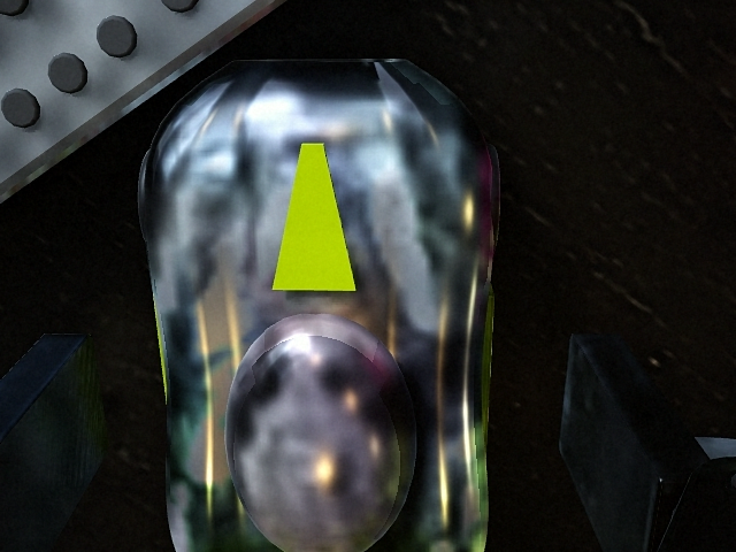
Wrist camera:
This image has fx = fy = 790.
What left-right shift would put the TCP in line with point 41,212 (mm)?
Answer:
Left by 50mm
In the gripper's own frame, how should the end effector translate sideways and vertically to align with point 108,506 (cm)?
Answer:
Left by 4.6cm, down by 3.8cm
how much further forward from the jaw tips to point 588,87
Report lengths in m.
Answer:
0.006m
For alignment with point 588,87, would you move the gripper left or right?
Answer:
Right
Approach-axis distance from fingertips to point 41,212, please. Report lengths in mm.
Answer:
11mm
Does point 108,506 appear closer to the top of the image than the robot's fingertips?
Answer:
No
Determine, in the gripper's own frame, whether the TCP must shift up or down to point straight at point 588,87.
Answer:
Up
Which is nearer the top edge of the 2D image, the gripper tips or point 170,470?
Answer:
The gripper tips
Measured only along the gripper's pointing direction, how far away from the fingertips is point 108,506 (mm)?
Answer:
12mm
